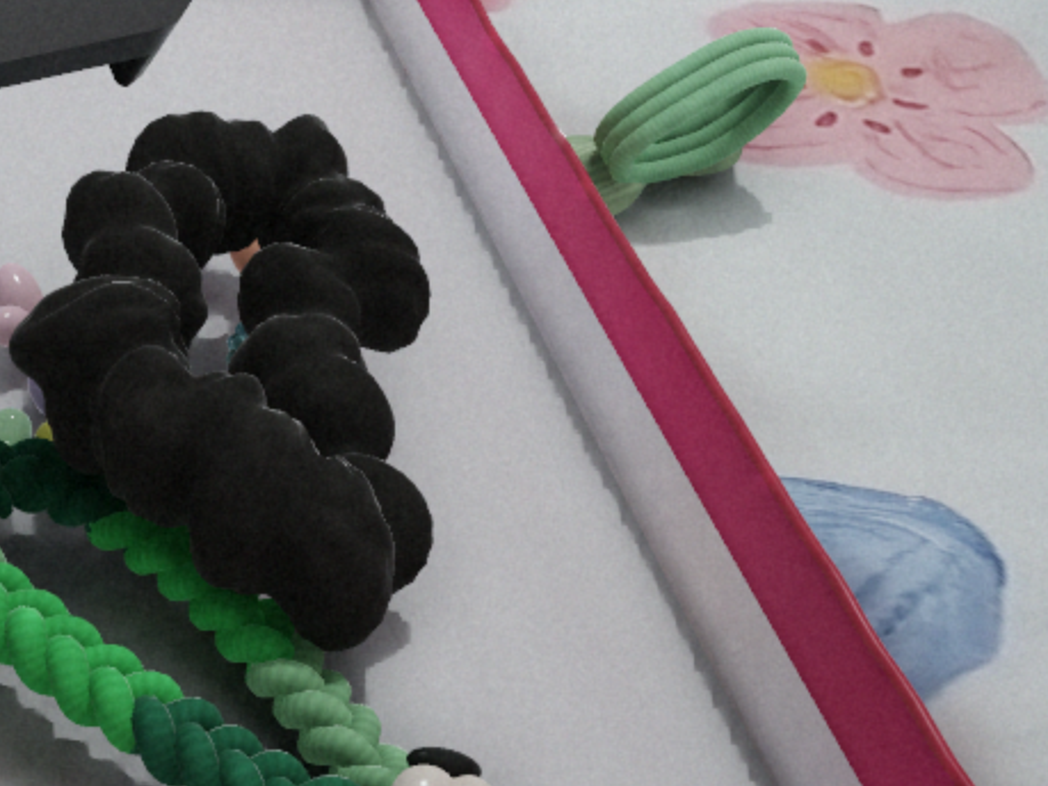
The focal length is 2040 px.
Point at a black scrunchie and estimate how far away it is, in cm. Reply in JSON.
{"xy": [106, 339], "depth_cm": 27.2}
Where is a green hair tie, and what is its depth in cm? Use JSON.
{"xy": [697, 90], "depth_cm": 37.8}
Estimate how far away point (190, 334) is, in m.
0.29
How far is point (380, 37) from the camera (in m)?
0.45
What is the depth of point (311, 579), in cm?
26.3
